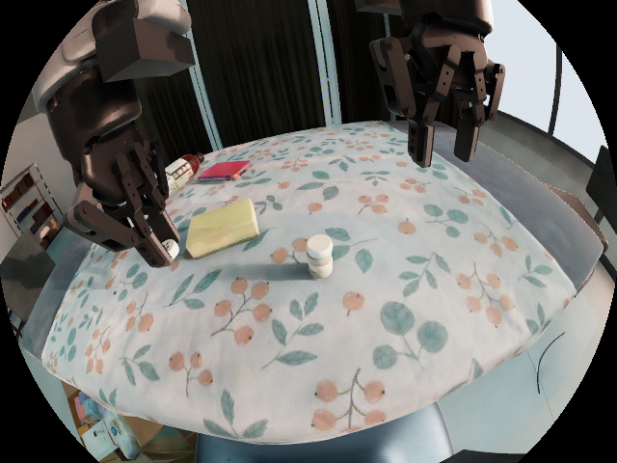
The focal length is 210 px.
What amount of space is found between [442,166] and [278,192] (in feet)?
1.10

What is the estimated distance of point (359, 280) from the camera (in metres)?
0.21

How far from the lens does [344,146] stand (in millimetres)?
494

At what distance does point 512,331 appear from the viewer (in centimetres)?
12.4

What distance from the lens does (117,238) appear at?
0.10m

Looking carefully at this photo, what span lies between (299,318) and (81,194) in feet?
0.65

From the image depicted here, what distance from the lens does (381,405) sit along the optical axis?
115 millimetres

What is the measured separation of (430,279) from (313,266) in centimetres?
12.3

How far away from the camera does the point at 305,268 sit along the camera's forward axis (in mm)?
232

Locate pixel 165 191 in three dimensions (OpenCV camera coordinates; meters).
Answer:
(-0.139, -0.039, 0.175)

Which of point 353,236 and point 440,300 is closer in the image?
point 440,300

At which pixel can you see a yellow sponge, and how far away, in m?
(218, 222), 0.271 m

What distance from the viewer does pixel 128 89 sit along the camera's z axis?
0.281 ft

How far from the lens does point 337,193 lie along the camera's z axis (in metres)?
0.34

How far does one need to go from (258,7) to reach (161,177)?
74.1cm

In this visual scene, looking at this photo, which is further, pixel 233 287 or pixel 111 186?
pixel 233 287

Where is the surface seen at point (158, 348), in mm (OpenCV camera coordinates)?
(-161, 126, 167)

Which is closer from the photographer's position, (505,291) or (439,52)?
(439,52)
